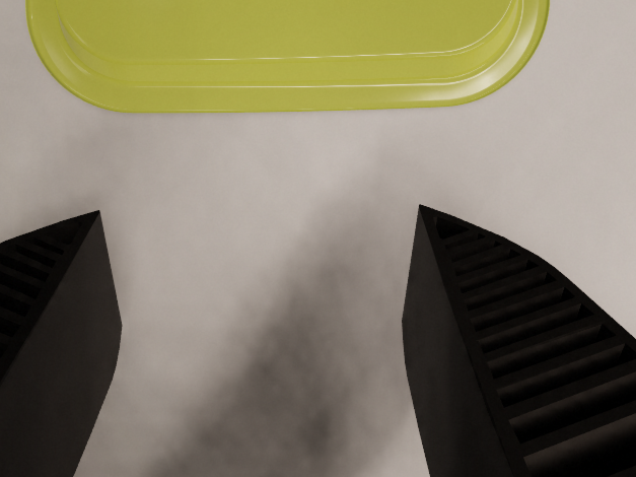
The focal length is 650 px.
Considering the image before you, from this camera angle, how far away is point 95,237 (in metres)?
0.092

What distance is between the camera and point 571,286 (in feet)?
0.262

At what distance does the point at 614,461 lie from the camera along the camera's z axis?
0.069 metres

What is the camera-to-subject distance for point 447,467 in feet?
0.261

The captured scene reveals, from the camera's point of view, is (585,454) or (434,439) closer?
(585,454)

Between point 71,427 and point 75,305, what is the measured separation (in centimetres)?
1.6

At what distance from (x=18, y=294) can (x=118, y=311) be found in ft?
0.086

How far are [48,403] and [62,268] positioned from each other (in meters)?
0.017

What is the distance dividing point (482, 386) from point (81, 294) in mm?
54

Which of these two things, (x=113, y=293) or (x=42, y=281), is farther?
(x=113, y=293)

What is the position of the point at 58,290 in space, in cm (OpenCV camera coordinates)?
(-3.2, 0.6, 8.0)

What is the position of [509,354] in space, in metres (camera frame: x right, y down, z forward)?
(0.021, 0.012, 0.070)

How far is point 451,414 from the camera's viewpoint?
0.253 feet

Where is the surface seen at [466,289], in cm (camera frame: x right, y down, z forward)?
(1.8, 0.6, 8.1)

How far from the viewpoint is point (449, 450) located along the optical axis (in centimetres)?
7.8

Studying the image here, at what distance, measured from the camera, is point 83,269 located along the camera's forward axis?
88mm

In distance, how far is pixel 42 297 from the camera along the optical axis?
0.257ft

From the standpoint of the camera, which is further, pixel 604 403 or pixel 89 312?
pixel 89 312

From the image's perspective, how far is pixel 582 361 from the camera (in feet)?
0.232
